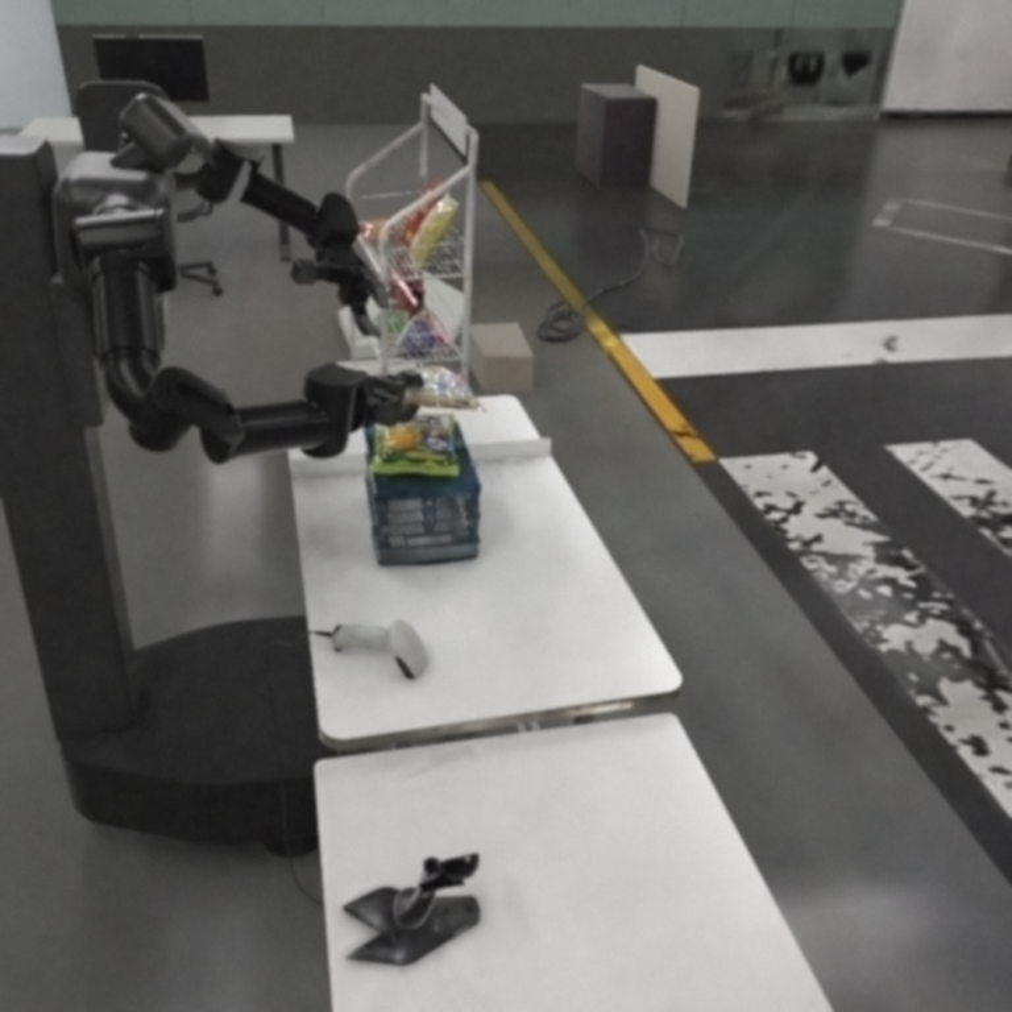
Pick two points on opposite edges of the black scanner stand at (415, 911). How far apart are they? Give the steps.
True span ≈ 8.4 cm
Endpoints: (403, 889), (436, 948)
Span in the image = √((436 − 403)² + (948 − 889)²) = 68 px
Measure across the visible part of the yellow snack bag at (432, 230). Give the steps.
True span ≈ 22.3 cm
Endpoints: (412, 261), (453, 200)
Span in the image = √((453 − 412)² + (261 − 200)²) = 73 px
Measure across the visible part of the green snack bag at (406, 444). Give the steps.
True span ≈ 14.9 cm
Endpoints: (375, 444), (452, 444)
Span in the image = 452 − 375 = 77 px
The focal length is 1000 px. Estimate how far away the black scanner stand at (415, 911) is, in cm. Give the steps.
Depth = focal length × true span / span in the image = 1000 × 8.4 / 68 = 123.5 cm
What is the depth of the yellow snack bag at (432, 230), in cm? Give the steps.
Depth = focal length × true span / span in the image = 1000 × 22.3 / 73 = 305.5 cm
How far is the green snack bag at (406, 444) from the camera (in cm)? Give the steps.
Depth = focal length × true span / span in the image = 1000 × 14.9 / 77 = 193.5 cm
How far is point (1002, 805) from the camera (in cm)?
245.0
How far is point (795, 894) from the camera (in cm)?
221.3
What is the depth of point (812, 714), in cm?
271.5
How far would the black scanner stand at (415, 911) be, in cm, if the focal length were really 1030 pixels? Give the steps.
Depth = focal length × true span / span in the image = 1030 × 8.4 / 68 = 127.2 cm
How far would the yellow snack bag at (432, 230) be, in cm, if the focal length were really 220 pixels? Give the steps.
Depth = focal length × true span / span in the image = 220 × 22.3 / 73 = 67.2 cm
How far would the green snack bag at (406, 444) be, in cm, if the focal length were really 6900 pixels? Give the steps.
Depth = focal length × true span / span in the image = 6900 × 14.9 / 77 = 1335.2 cm
